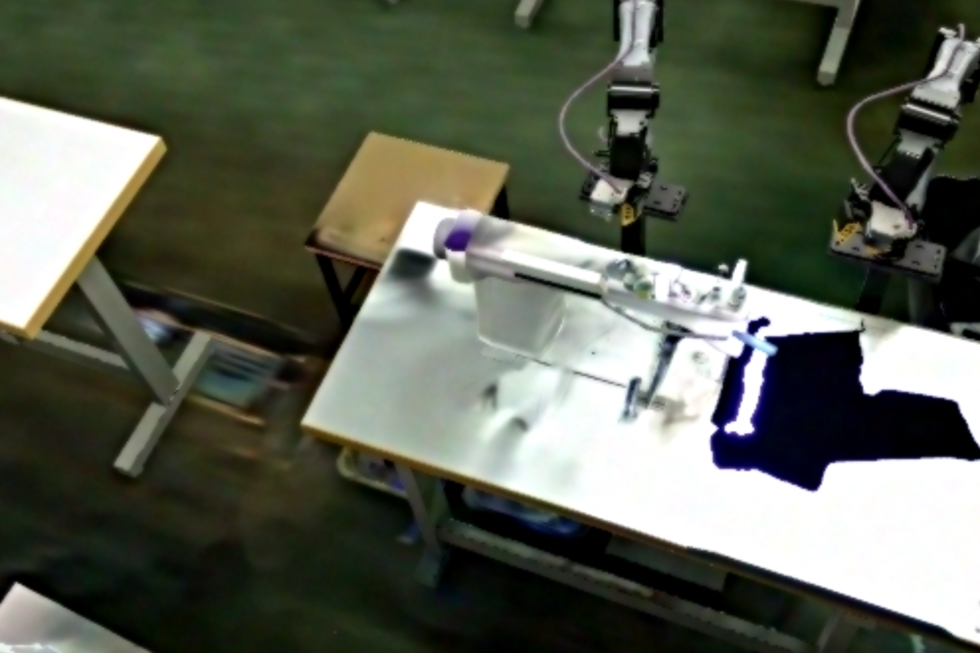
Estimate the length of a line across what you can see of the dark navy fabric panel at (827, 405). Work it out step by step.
Physical span ~ 41.5 cm
Opposite edges: (716, 403), (959, 408)
Span in the image = sqrt((959 - 716)**2 + (408 - 403)**2) = 243 px
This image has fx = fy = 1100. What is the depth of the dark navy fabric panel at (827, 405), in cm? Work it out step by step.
Depth = focal length * physical span / span in the image = 1100 * 41.5 / 243 = 187.9 cm
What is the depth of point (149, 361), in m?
2.841
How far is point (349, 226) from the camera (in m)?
2.732
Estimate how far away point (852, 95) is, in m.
3.370
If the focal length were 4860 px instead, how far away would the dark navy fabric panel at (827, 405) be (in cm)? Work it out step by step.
Depth = focal length * physical span / span in the image = 4860 * 41.5 / 243 = 830.0 cm
